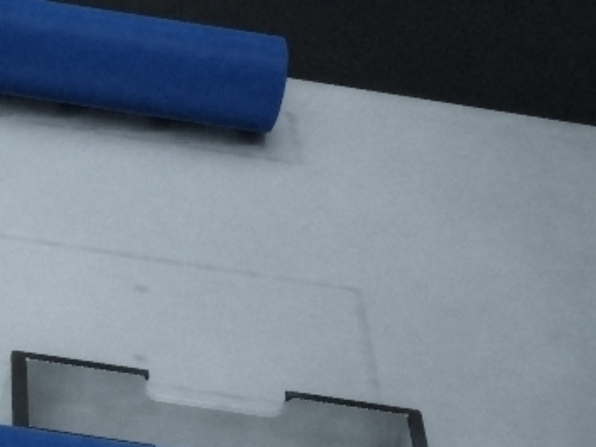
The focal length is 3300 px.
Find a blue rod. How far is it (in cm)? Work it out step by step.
Position in the image: (237, 63)
Endpoints: (114, 109), (128, 13)
Size in pixels = sqrt((128 - 114)^2 + (109 - 13)^2) = 97 px
True size: about 1.5 cm
Distance from the camera = focal length * true size / size in pixels = 3300 * 1.5 / 97 = 51.0 cm
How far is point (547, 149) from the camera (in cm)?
52.5
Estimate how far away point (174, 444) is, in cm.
43.1
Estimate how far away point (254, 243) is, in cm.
48.4
